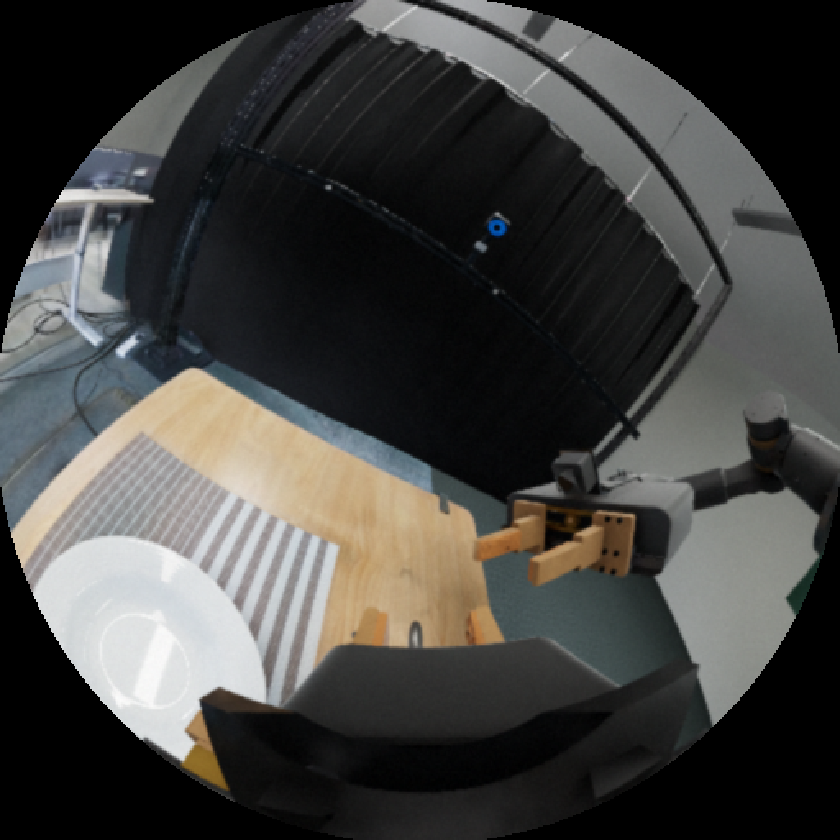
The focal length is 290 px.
Question: how far up or down should you move the gripper, in its own frame, to line up on the surface at [178, 639]?
Answer: 117 mm down

Question: how much do we shift the wrist sideways to center the fingers on the surface at [345, 507]
Answer: 108 mm left

Question: The gripper needs to line up with the surface at [178, 639]; what side-to-side move does that take?
Answer: 205 mm left

Question: Which way, and how far, should the hand shift sideways to be centered on the surface at [281, 491]?
Answer: 184 mm left

Question: Tell me how far into the scene the surface at [178, 639] sits, measured from the camera.
Answer: 134 mm

